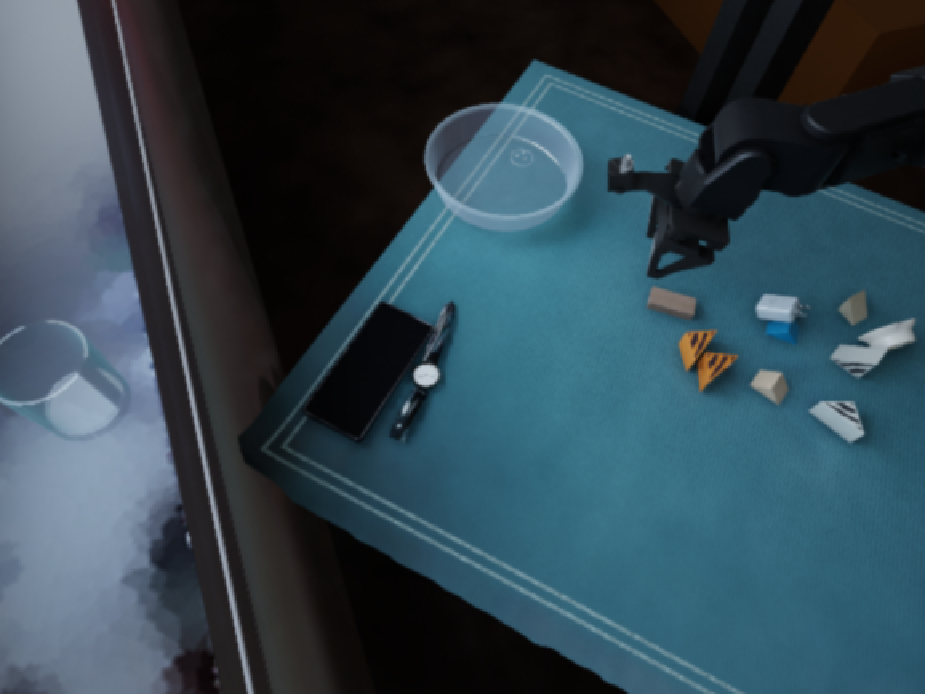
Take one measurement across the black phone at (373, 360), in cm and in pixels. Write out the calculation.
Real span ≈ 17.3 cm
Edge pixels: (329, 428), (407, 311)
Apparent span = √((407 − 329)² + (428 − 311)²) = 141 px
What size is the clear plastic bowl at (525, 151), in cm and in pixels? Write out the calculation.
Real span ≈ 21.6 cm
Edge pixels: (426, 167), (582, 167)
Apparent span = 582 − 426 = 156 px
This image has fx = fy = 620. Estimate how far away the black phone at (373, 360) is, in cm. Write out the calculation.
Distance from the camera = focal length × real span / apparent span = 620 × 17.3 / 141 = 76.1 cm
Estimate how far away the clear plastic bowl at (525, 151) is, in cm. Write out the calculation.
Distance from the camera = focal length × real span / apparent span = 620 × 21.6 / 156 = 85.8 cm
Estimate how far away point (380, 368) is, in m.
0.73
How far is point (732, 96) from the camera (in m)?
1.09
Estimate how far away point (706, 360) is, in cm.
74.6
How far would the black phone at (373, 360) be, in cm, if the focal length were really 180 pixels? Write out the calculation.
Distance from the camera = focal length × real span / apparent span = 180 × 17.3 / 141 = 22.1 cm
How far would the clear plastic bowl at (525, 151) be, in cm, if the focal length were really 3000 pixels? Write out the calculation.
Distance from the camera = focal length × real span / apparent span = 3000 × 21.6 / 156 = 415.4 cm
